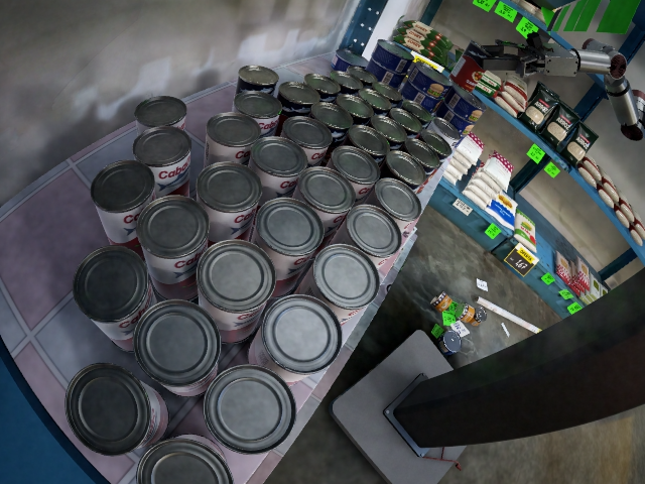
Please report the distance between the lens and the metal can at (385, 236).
275 mm.

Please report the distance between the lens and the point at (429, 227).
1355 mm.

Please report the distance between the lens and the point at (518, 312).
1254 mm.

